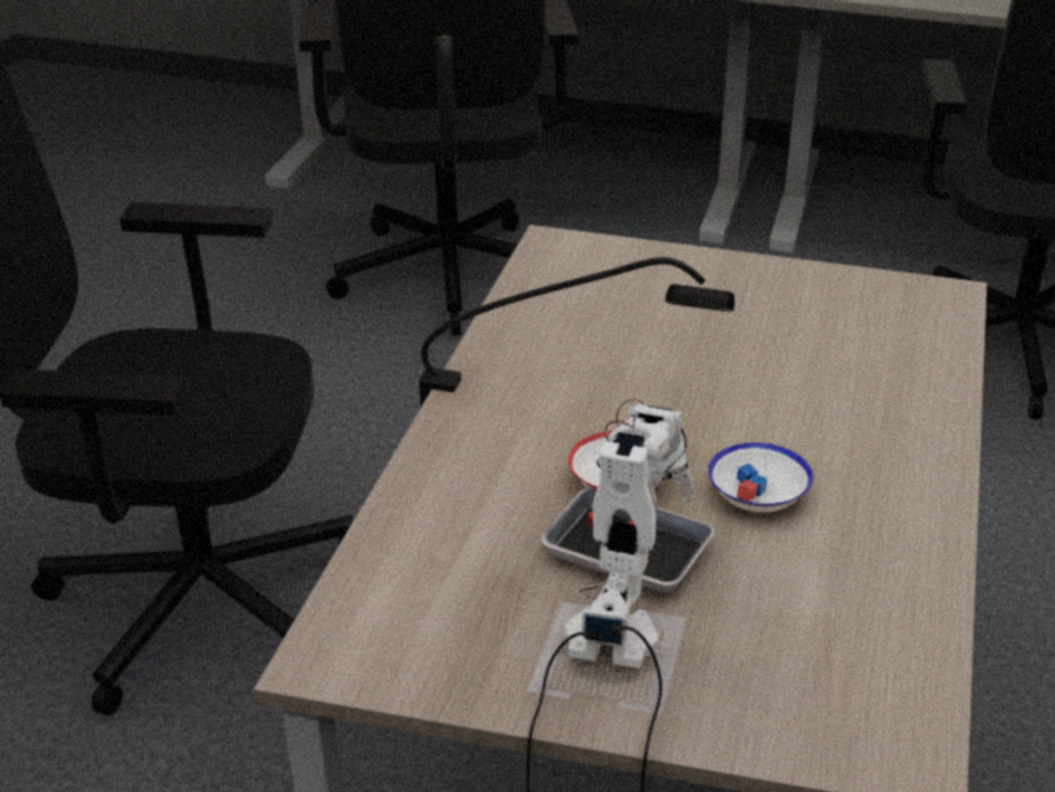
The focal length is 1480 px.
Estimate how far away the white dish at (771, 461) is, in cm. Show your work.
Physical size ≈ 13.9 cm
Opposite edges: (709, 477), (813, 477)
Size in pixels = 813 - 709 = 104 px
Depth = focal length * physical size / size in pixels = 1480 * 13.9 / 104 = 197.8 cm
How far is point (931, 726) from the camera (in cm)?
166.6
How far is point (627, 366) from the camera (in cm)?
225.2
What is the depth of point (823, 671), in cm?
173.1
